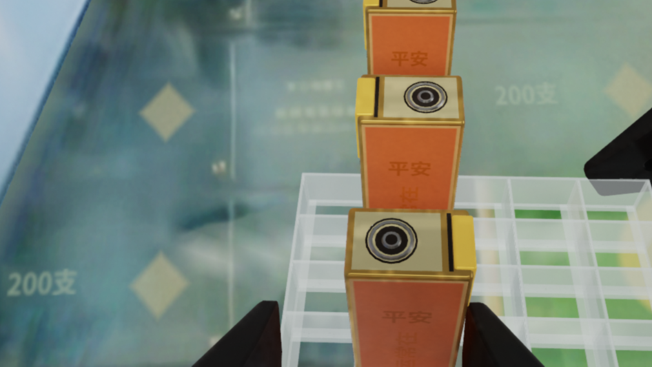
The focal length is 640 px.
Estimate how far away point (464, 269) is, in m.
0.086
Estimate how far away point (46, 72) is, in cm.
21.9
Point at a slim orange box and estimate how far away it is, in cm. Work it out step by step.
Location: (392, 268)
Opposite edges: (345, 287), (473, 287)
Span in the image = 473 - 345 = 128 px
True span ~ 1.7 cm
Depth = focal length * true span / span in the image = 640 * 1.7 / 128 = 8.5 cm
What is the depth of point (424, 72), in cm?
13.3
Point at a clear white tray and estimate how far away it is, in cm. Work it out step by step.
Location: (589, 295)
Opposite edges: (577, 348), (580, 177)
Span in the image = sqrt((580 - 577)**2 + (348 - 177)**2) = 171 px
True span ~ 4.6 cm
Depth = focal length * true span / span in the image = 640 * 4.6 / 171 = 17.2 cm
